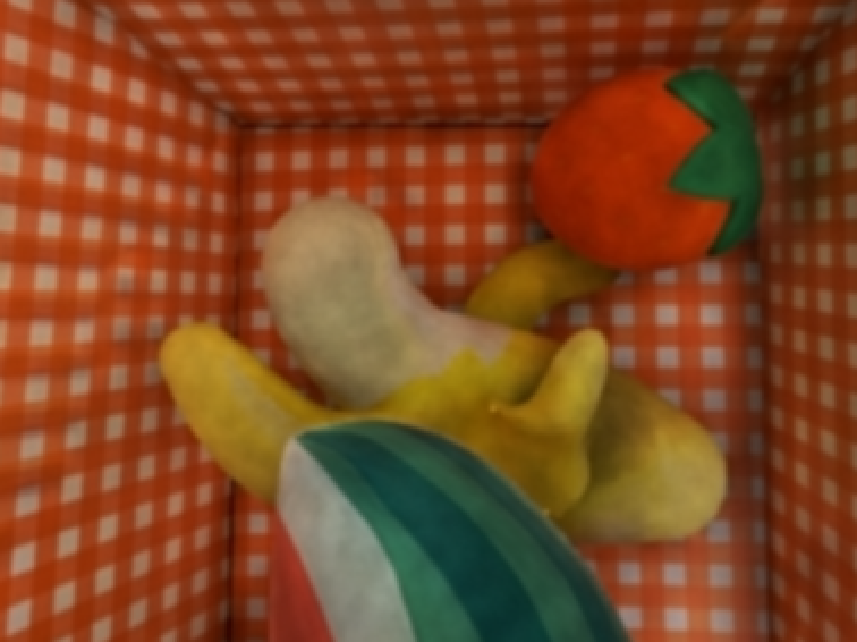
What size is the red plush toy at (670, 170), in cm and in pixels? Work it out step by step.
True size ≈ 4.9 cm
Endpoints: (530, 170), (761, 170)
Size in the image = 761 − 530 = 231 px
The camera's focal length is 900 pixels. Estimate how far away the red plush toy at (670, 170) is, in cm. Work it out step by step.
Depth = focal length × true size ÷ size in the image = 900 × 4.9 ÷ 231 = 19.1 cm
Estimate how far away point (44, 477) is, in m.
0.175
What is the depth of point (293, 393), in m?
0.183
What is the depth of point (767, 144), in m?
0.215
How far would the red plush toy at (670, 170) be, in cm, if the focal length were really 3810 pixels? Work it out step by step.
Depth = focal length × true size ÷ size in the image = 3810 × 4.9 ÷ 231 = 80.8 cm
